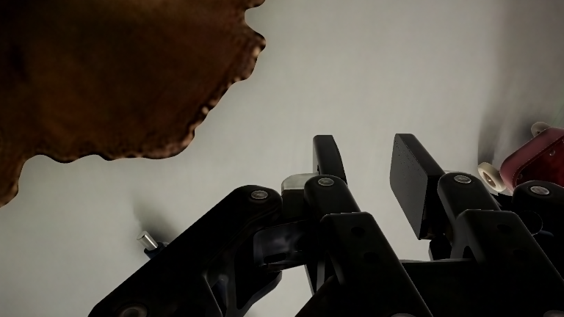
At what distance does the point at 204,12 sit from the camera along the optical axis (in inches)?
7.51

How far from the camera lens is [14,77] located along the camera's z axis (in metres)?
0.19

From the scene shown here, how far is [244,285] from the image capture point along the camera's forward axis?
0.12 metres

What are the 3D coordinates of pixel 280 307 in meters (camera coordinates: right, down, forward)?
(-0.001, 0.100, 0.309)

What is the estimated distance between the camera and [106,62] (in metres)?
0.20

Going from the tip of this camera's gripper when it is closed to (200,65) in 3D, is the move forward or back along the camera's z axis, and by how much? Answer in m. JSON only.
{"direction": "forward", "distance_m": 0.023}

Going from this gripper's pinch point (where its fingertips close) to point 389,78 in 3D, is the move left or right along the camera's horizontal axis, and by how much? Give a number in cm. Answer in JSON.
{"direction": "right", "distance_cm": 3.2}

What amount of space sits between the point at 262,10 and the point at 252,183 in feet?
0.32

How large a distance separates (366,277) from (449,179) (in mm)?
55

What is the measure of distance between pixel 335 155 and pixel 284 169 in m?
0.12

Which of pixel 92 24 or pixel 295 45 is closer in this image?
pixel 92 24

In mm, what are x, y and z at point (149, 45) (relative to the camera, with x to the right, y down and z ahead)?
(-56, -48, 197)

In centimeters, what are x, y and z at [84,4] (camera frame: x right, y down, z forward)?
(-8.3, -6.5, 19.4)

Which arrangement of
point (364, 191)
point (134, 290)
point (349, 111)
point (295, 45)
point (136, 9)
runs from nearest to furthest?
point (134, 290)
point (136, 9)
point (295, 45)
point (349, 111)
point (364, 191)

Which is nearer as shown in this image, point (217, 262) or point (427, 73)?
point (217, 262)

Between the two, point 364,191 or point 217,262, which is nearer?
point 217,262

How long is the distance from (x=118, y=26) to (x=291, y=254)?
0.13m

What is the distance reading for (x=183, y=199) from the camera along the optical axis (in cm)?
26.4

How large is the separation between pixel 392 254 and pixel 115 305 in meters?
0.05

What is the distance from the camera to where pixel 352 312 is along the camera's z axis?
0.08 m

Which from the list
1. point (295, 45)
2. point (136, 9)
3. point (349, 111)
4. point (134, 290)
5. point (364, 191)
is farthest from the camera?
point (364, 191)

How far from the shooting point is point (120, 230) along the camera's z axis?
0.859 feet

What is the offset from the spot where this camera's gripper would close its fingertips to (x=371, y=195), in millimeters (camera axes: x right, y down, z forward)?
(27, 23, 120)

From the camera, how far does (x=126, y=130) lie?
0.19m

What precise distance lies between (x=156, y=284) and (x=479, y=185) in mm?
86

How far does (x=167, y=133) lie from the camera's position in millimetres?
195

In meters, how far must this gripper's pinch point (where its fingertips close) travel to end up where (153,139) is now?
0.09
